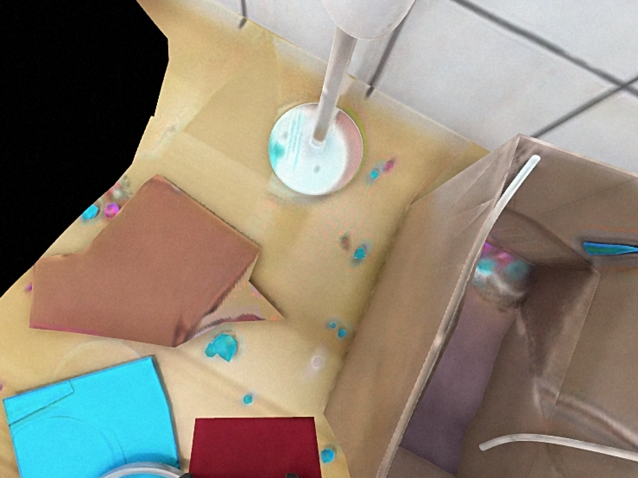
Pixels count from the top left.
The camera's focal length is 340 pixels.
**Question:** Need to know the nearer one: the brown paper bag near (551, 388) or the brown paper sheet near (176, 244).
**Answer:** The brown paper bag.

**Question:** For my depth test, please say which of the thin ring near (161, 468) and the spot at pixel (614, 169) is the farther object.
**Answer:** The thin ring near (161, 468).

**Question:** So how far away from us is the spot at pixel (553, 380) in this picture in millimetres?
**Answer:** 169 mm.

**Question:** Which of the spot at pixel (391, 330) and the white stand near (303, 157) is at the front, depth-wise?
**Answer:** The spot at pixel (391, 330).

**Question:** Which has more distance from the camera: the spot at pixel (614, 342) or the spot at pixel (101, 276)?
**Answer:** The spot at pixel (101, 276).

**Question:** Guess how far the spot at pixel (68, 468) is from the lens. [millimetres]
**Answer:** 183 mm.

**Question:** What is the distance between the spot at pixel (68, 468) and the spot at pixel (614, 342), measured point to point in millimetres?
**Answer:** 292 mm.

